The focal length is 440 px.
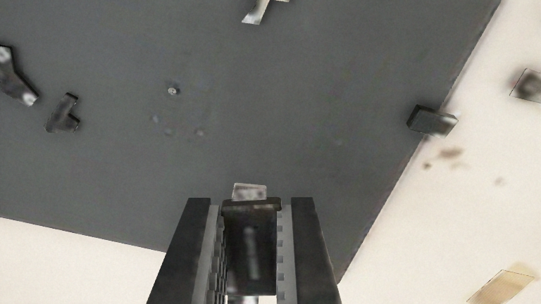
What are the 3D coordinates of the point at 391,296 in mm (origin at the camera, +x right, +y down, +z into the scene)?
(44, 53, 162)

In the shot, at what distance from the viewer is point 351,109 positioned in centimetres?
11.9

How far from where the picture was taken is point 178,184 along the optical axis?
0.132m

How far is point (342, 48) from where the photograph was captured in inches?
4.32

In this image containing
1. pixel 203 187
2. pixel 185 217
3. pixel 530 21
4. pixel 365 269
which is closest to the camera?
pixel 185 217

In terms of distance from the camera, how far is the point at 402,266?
6.06 inches

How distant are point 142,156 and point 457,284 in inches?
4.66

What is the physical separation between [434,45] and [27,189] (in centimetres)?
12.3

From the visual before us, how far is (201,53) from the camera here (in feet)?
0.362

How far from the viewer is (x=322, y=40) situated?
0.109 metres

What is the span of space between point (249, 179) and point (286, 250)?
51mm

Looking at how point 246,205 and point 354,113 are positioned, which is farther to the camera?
point 354,113

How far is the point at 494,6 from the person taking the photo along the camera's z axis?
10.4cm

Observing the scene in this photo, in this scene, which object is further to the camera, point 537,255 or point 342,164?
point 537,255

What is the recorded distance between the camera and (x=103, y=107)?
0.388 feet

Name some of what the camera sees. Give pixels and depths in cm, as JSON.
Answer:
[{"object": "small dark phone component", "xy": [70, 124], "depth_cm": 11.9}, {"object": "small zigzag phone component", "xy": [24, 95], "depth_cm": 11.4}, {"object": "long metal bracket", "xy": [260, 4], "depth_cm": 10.2}]

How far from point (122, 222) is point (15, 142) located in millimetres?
39

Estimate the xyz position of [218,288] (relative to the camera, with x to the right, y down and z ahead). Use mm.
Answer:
(-10, 26, 84)
